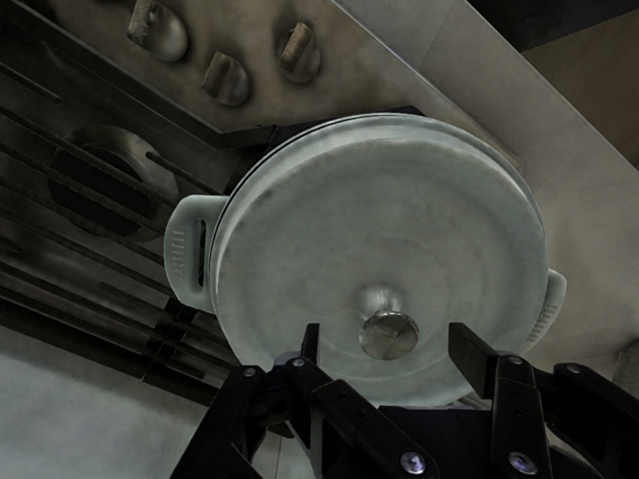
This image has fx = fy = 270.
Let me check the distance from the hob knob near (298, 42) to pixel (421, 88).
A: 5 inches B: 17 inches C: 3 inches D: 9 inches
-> A
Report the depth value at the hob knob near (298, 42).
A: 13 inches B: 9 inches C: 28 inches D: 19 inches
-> B
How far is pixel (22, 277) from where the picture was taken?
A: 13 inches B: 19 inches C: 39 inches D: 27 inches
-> A
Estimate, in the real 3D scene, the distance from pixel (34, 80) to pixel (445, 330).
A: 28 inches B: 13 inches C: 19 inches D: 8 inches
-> C
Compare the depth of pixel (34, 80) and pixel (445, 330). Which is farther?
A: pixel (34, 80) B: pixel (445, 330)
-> A
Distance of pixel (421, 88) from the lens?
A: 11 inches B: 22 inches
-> A
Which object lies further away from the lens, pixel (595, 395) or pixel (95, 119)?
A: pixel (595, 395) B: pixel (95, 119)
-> B
